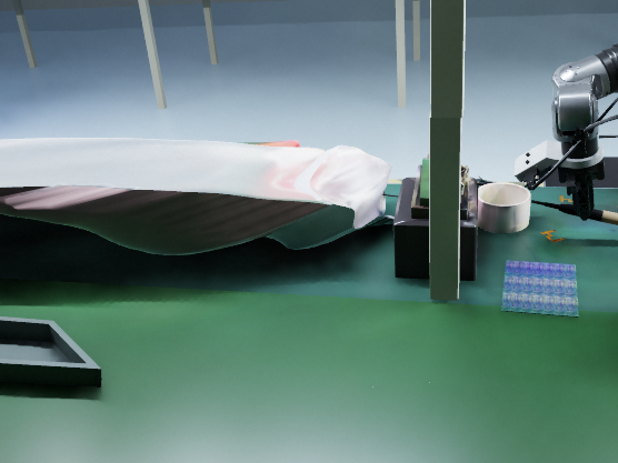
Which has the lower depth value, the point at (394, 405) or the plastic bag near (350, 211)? point at (394, 405)
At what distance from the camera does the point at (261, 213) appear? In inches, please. 41.4
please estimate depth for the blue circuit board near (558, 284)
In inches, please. 39.8
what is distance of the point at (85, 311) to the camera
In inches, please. 41.6
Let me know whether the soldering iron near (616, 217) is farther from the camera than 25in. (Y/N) Y
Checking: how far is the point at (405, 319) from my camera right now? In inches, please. 38.3
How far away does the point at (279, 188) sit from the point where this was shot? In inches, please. 43.1
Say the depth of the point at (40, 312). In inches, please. 41.8
